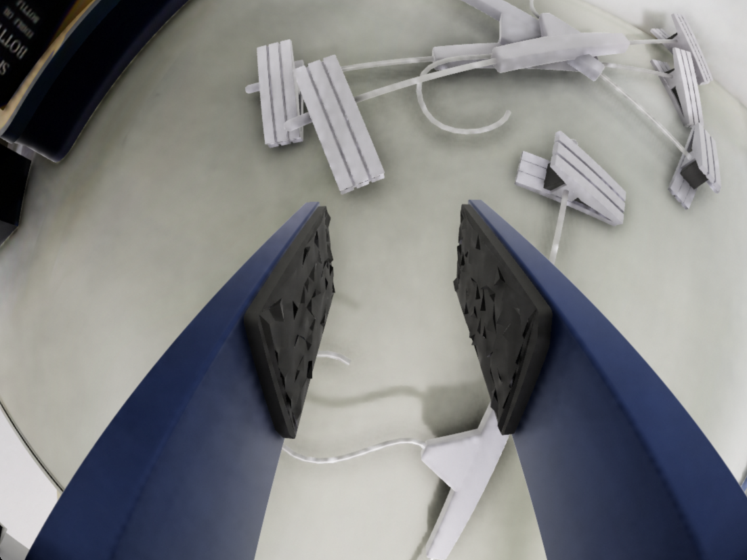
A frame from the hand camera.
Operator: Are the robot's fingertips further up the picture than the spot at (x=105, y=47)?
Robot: Nope.
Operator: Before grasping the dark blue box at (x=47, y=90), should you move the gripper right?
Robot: Nope.
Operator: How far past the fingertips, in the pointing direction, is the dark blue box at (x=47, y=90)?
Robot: 3 inches.
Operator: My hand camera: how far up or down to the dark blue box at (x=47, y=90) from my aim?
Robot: 3 inches up.
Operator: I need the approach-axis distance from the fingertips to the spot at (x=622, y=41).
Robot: 3 inches.
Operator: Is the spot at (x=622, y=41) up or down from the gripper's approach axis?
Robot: Up.
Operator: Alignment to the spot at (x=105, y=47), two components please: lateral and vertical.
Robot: 8 inches to the left and 5 inches up.
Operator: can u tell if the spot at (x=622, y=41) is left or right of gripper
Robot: Right.
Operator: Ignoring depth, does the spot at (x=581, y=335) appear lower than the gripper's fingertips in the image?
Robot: Yep.
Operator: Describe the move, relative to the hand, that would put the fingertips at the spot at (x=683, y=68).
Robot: 7 inches to the right, 4 inches up and 4 inches forward.
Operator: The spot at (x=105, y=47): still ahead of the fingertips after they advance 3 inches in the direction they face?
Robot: Yep.
